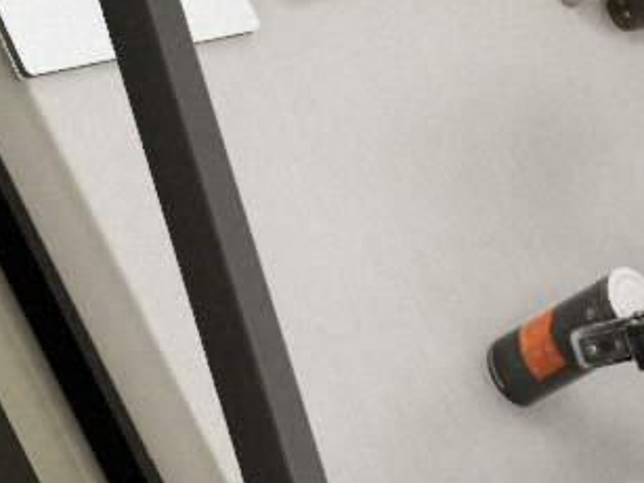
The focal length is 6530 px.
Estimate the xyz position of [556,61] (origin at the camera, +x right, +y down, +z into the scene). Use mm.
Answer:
(129, -99, 3593)

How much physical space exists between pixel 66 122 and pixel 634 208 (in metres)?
0.46

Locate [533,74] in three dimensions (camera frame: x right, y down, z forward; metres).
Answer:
(0.116, -0.091, 3.571)

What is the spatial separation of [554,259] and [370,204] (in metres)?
0.15

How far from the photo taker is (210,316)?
8.372 feet

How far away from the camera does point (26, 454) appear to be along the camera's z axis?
334.7 centimetres

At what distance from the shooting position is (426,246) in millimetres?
3426

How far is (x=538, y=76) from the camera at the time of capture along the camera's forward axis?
357.3 cm

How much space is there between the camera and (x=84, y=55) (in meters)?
3.27

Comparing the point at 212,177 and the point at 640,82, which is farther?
the point at 640,82

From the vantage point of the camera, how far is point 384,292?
11.091 ft

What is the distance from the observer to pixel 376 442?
3.32 metres

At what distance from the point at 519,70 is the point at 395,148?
144 millimetres

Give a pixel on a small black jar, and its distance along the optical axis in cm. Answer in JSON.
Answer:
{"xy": [535, 376], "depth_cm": 340.1}

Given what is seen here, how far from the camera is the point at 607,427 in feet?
11.40

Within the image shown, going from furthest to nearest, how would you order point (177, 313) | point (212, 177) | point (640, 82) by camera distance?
point (640, 82) > point (177, 313) > point (212, 177)

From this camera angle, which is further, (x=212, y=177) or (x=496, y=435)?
(x=496, y=435)

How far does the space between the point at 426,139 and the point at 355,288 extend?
137 mm
